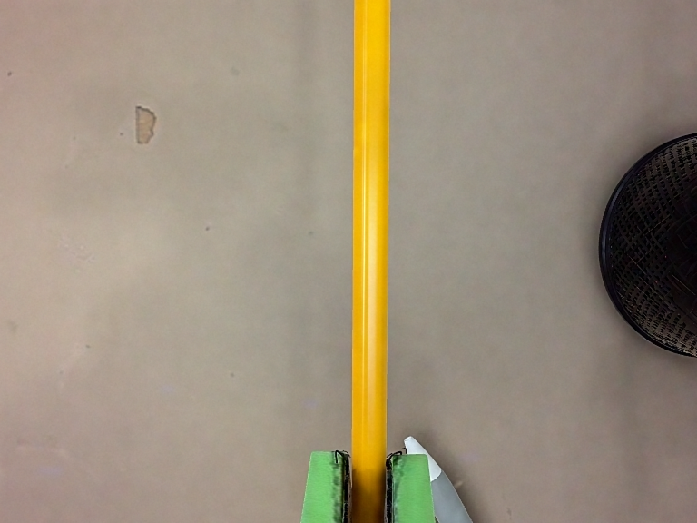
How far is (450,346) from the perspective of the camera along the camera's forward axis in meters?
0.256

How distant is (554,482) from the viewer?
26.2cm

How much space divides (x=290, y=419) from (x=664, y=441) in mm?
140

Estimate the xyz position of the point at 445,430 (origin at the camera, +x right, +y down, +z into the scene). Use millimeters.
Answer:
(35, 62, 258)

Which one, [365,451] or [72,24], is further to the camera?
[72,24]

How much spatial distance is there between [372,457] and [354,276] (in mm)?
37

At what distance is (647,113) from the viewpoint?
0.256m

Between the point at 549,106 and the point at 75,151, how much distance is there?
0.167 metres

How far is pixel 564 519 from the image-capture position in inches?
10.37

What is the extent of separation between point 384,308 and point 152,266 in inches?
4.99

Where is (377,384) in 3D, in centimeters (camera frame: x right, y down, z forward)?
(0.6, 2.5, 14.4)

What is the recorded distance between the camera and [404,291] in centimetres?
25.3

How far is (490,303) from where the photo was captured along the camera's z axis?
25.6 cm

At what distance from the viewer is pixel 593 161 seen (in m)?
0.255

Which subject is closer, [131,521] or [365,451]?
[365,451]

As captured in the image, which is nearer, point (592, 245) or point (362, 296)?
point (362, 296)

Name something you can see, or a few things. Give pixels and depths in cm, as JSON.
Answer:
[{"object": "pencil", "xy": [373, 500], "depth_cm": 14.6}]

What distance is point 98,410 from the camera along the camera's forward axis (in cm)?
24.8
